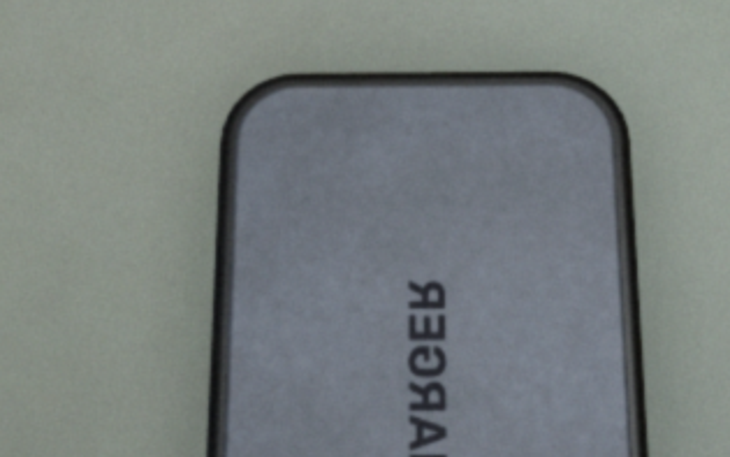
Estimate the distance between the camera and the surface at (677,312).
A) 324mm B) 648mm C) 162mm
C)
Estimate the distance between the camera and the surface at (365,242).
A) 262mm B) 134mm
B)
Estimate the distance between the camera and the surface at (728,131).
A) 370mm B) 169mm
B)
